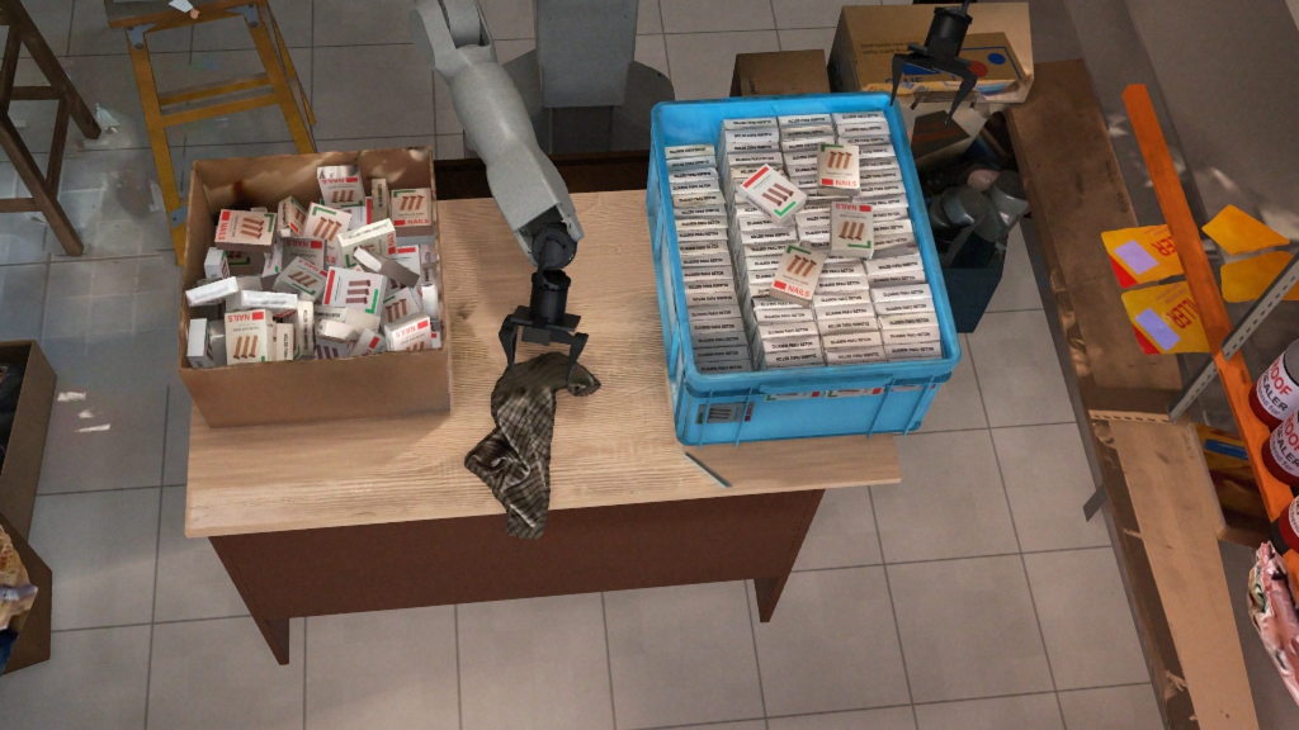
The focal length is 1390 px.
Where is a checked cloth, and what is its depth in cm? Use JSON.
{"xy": [515, 450], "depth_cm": 226.8}
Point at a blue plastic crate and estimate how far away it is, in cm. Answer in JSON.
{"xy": [888, 364], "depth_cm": 211.5}
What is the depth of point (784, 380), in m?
2.11
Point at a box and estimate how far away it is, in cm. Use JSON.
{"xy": [245, 339], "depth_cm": 212.1}
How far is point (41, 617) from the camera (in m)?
2.81
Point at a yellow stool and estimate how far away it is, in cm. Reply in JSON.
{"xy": [118, 13], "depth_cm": 269.9}
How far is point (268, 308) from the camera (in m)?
2.14
